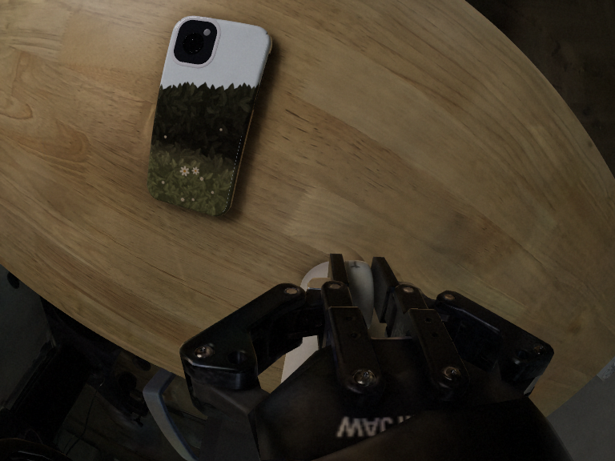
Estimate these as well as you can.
**Check whether the point at (496, 32) lies at a greater depth than the point at (162, 381).
(A) No
(B) Yes**
(A) No

**Identify whichever of the point at (335, 234) and the point at (183, 390) lies farther from the camera.
(A) the point at (183, 390)
(B) the point at (335, 234)**
(A) the point at (183, 390)

**is the point at (359, 224) closer than 50 centimetres to the camera
(A) No
(B) Yes**
(B) Yes

